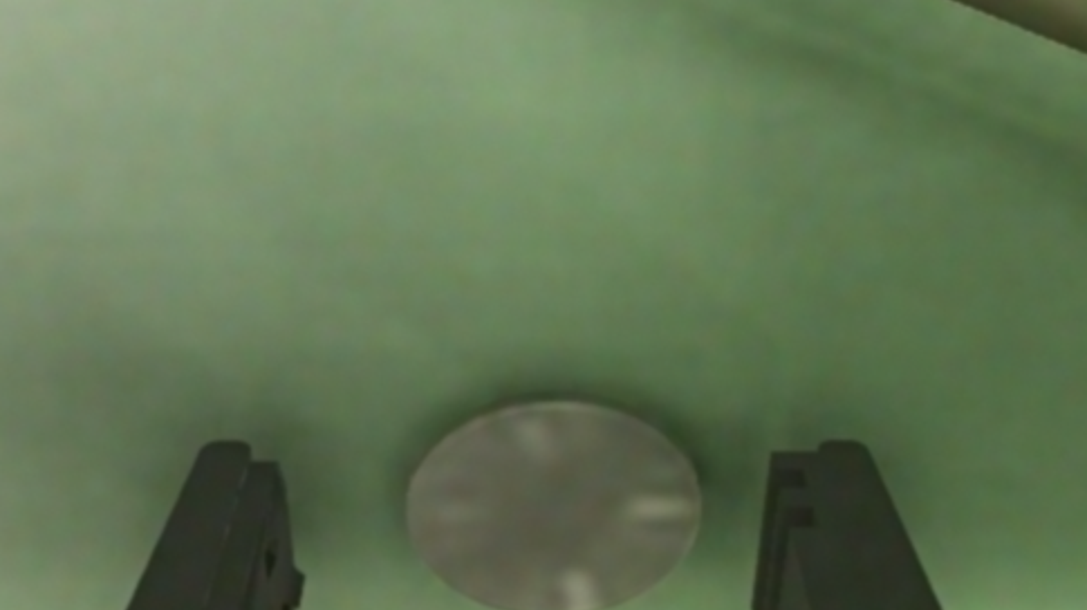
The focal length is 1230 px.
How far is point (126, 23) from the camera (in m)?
0.079
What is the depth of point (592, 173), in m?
0.085
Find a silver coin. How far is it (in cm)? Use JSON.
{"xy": [521, 496], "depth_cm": 9.9}
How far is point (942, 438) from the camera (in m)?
0.099
